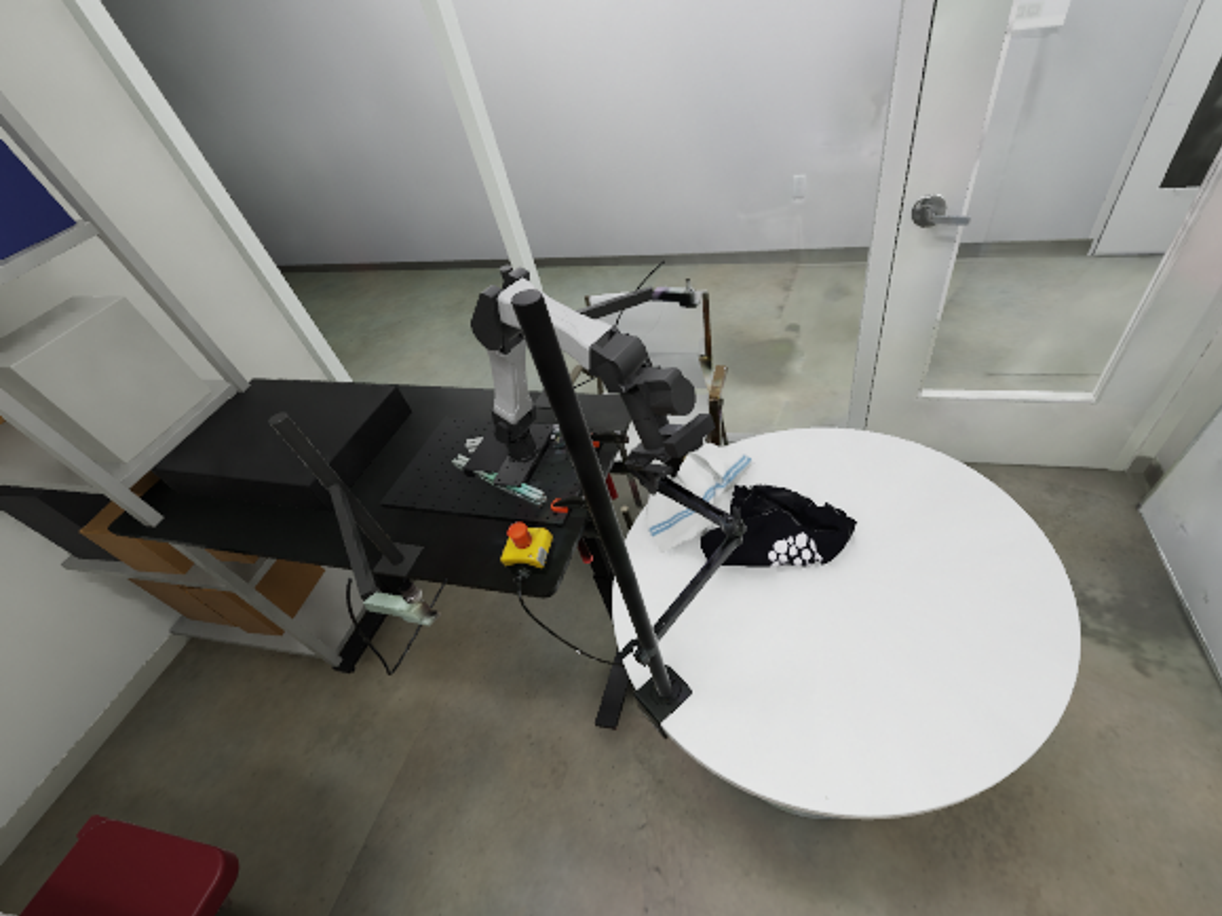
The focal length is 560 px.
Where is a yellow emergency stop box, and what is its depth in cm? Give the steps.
Position in the image: (545, 545)
Edges: (507, 567), (555, 540)
Size in pixels = sqrt((555 - 507)**2 + (567 - 540)**2) = 55 px
Physical size ~ 10.6 cm
Distance = focal length * physical size / size in pixels = 560 * 10.6 / 55 = 107.9 cm
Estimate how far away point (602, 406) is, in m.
1.427
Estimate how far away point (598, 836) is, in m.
1.518
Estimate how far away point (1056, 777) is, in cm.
147.9
